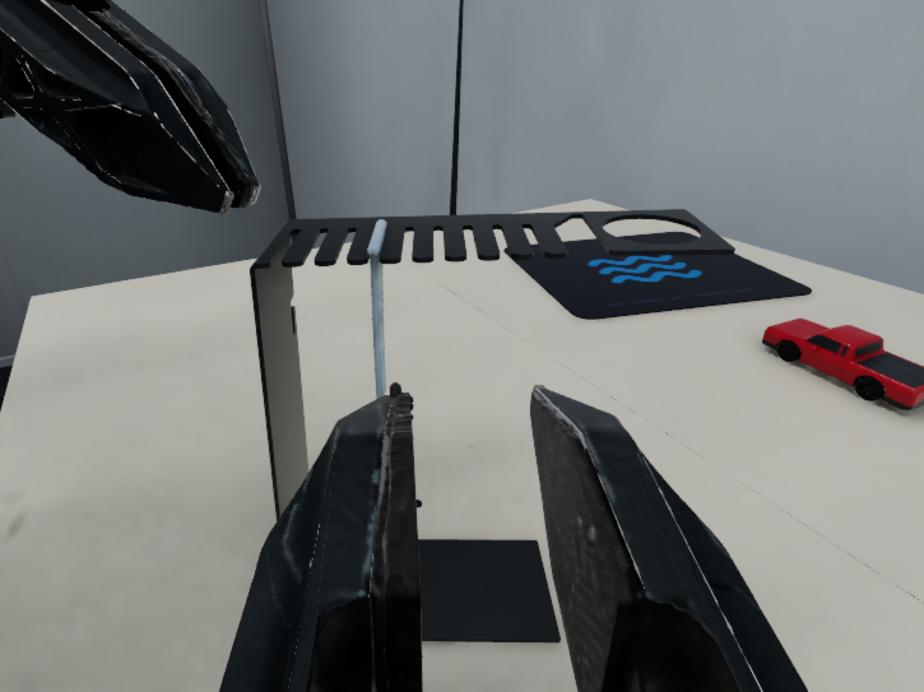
Query: displacement to the spot at (217, 690), fingertip origin, gripper axes
Measure in cm. Number only. Count right and down and forward as positive.
Result: [-8.8, 17.3, 3.9]
Query: displacement to the black stand located at (277, 402), fingertip origin, gripper axes
Measure in cm. Number only. Count right and down and forward as positive.
Result: [-5.9, 5.5, 7.4]
Query: displacement to the spot at (120, 89), fingertip origin, gripper axes
Measure in cm. Number only. Positive means right and down and forward.
Result: [-7.1, -5.2, 3.4]
Query: Please find the distance between the red toy car and the gripper's fingertips. Measure in cm. Number only.
Result: 41.7
